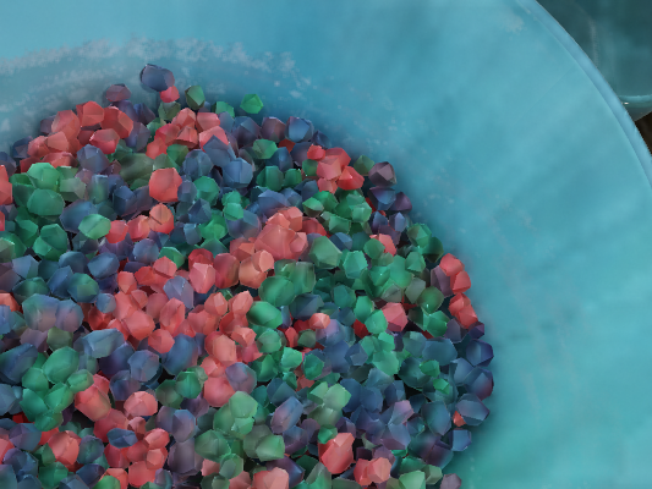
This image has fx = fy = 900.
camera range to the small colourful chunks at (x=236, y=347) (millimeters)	190
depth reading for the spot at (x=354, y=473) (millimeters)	183
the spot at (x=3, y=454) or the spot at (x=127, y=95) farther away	spot at (x=127, y=95)
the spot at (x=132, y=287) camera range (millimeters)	186
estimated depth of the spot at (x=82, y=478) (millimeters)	176
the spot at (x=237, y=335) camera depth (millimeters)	185
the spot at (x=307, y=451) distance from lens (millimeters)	191
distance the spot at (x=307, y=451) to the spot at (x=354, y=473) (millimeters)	13
